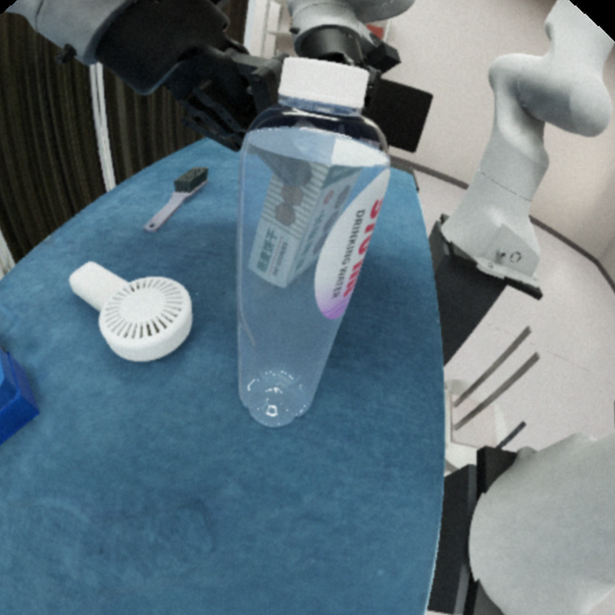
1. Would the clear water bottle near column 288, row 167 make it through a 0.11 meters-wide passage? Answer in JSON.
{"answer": true}
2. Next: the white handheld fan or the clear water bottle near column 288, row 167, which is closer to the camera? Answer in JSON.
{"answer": "clear water bottle"}
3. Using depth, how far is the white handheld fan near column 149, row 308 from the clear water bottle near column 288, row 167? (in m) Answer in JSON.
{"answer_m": 0.213}
